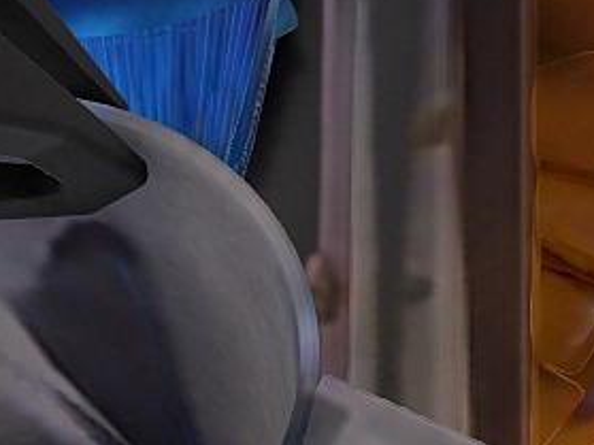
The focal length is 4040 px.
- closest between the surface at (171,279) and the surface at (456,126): surface at (171,279)
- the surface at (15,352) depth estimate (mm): 719
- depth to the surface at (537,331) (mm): 901
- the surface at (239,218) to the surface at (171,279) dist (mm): 47
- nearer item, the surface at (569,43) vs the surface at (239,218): surface at (239,218)
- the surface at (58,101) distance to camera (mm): 613
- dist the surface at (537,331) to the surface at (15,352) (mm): 210
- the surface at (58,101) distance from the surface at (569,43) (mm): 335
